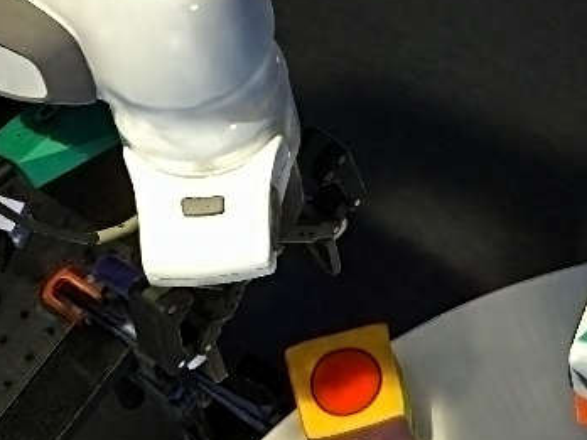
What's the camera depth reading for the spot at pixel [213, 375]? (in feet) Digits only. 4.0
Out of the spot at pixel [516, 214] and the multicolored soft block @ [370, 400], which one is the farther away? spot at pixel [516, 214]
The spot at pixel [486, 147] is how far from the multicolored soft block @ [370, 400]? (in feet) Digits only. 3.4
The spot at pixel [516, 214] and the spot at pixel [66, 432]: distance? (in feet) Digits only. 3.3
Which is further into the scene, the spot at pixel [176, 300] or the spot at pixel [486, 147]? spot at pixel [486, 147]
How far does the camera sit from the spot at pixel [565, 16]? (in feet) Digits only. 8.6
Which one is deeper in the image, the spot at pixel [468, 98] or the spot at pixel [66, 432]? spot at pixel [468, 98]
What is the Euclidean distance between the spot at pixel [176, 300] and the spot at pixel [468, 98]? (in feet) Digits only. 4.9
